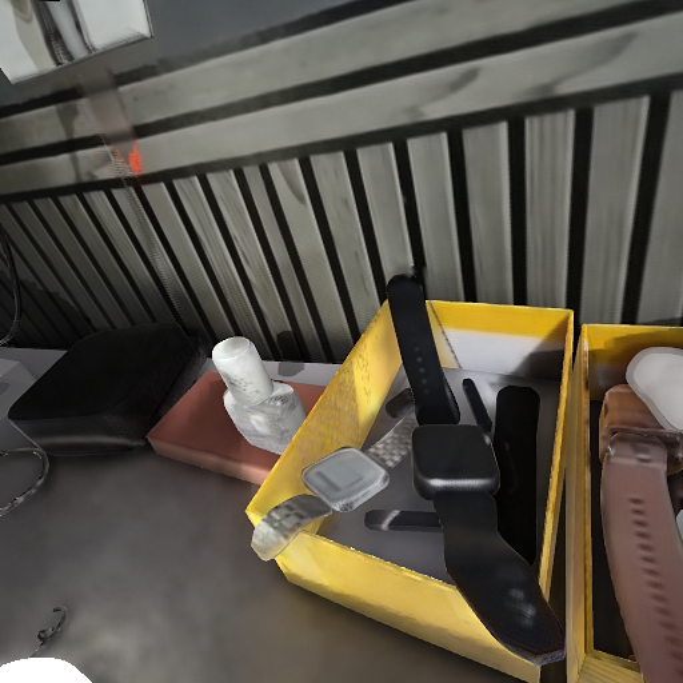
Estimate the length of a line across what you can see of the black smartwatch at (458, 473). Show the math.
Actual size ≈ 3.8 cm
Edges: (414, 491), (495, 460)
Size in the image = √((495 − 414)² + (491 − 460)²) = 87 px
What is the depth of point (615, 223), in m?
0.20
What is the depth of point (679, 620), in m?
0.11
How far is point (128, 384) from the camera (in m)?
0.27
